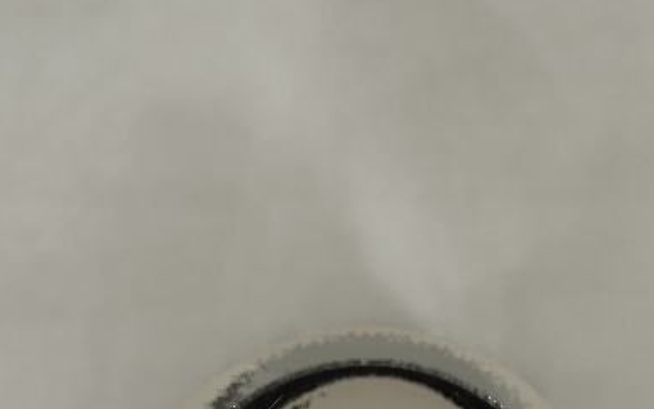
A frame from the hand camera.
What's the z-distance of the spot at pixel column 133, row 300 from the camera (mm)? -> about 185 millimetres
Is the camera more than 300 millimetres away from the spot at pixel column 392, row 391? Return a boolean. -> false
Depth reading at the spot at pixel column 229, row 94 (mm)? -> about 195 millimetres
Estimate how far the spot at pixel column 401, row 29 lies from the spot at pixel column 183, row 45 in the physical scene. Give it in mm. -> about 51 millimetres
